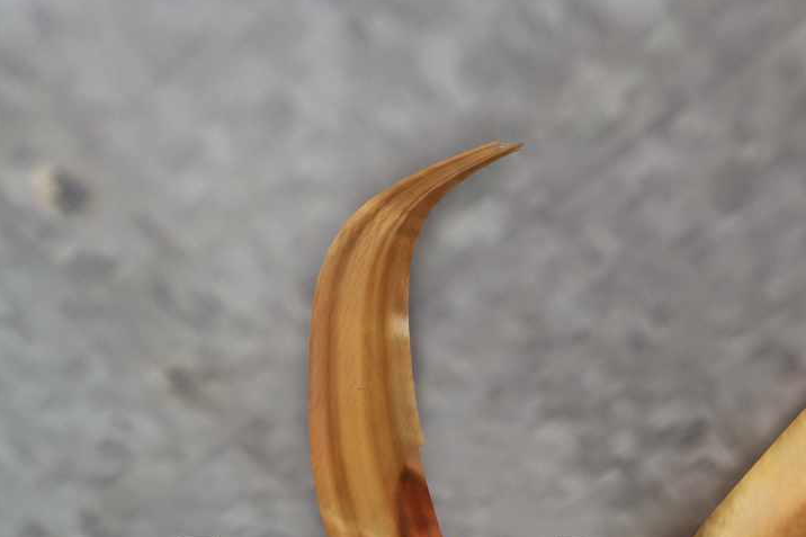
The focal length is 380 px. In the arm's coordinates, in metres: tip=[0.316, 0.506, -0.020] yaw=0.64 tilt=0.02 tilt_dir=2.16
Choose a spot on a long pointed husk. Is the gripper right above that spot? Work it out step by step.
Long pointed husk: pixel (370, 520)
Where the gripper would land: (386, 457)
Offset right in the image ~ -0.005 m
Offset up in the image ~ -0.025 m
Image right, in the arm's axes = (cos(yaw), sin(yaw)) = (cos(0.64), sin(0.64)) = (0.802, 0.597)
Image up, in the arm's axes = (-sin(yaw), cos(yaw)) = (-0.597, 0.802)
Move = offset right * image right + offset up * image up = -0.005 * (0.802, 0.597) + (-0.025) * (-0.597, 0.802) = (0.011, -0.023) m
Goal = tip + move = (0.316, 0.506) + (0.011, -0.023) = (0.327, 0.483) m
Distance to move = sqrt(0.011**2 + (-0.023)**2) = 0.025 m
Lined up (within 0.02 m)? 0.025 >= 0.02, so no
